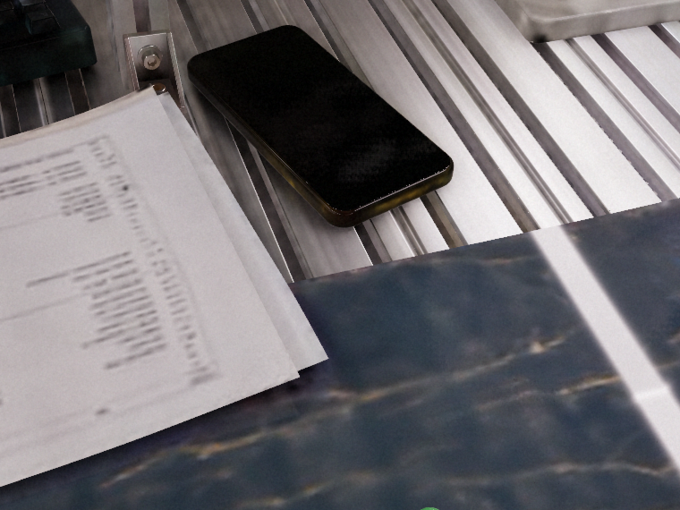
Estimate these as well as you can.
- Which has the larger depth value, the spot at [377, 497] or the spot at [301, 14]?
= spot at [301, 14]
- Which has the larger depth value, the black phone at [397, 161] or the spot at [359, 52]?
= spot at [359, 52]
- Which has the larger depth value, the spot at [209, 305] or the spot at [512, 31]?
= spot at [512, 31]
- Could you estimate how far the spot at [277, 121] is from the camera (cm)? Leave out the unit.
= 53.6
- please estimate depth for the spot at [480, 97]
Give it in cm. Leave out the unit.
= 58.0
- need distance the black phone at [397, 161] to the spot at [480, 97]
Give it in cm. Leave out the unit.
= 9.3
